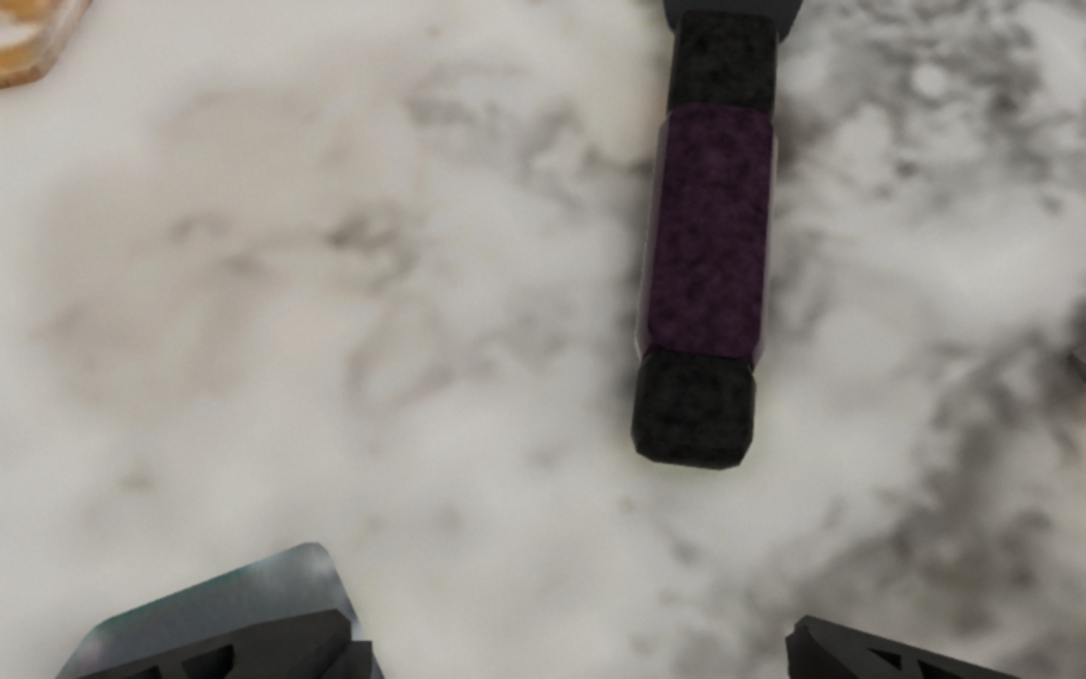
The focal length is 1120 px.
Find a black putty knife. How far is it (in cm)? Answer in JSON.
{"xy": [683, 328], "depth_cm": 16.8}
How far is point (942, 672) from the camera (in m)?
0.103
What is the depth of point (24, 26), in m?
0.202
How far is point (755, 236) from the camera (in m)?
0.175
